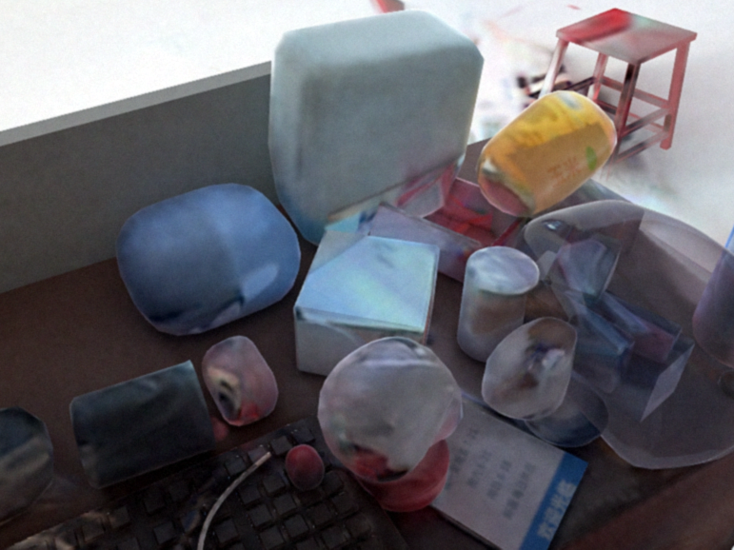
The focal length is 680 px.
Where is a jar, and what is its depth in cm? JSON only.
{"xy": [506, 286], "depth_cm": 54.8}
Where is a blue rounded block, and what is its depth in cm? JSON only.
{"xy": [237, 268], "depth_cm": 61.7}
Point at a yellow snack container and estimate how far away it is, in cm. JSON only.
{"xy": [535, 186], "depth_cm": 65.3}
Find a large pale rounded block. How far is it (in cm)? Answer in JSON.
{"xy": [400, 127], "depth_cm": 65.1}
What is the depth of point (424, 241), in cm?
69.5
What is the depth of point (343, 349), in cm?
57.4
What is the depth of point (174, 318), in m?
0.615
